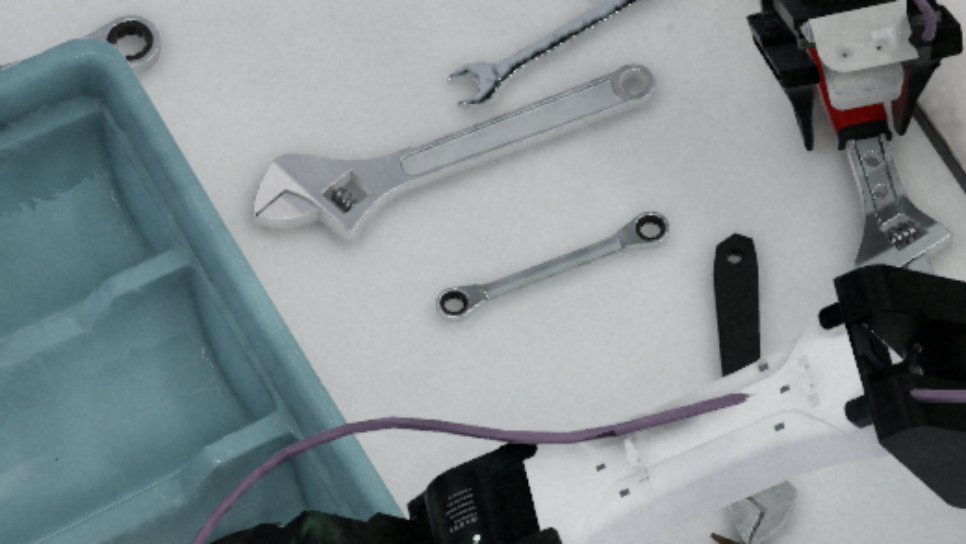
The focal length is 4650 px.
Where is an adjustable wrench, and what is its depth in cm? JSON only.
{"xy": [731, 284], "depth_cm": 263.1}
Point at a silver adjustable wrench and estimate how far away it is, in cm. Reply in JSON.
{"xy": [312, 197], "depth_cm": 264.8}
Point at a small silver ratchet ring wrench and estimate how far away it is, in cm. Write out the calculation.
Pixel: (477, 292)
Edges: (437, 310), (669, 222)
Span in the image = √((669 − 437)² + (310 − 222)²) = 248 px
Physical span ≈ 14.3 cm
Distance from the camera = focal length × physical span ÷ span in the image = 4650 × 14.3 ÷ 248 = 268.1 cm
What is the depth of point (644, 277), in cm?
264.4
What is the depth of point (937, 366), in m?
2.277
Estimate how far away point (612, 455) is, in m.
2.268
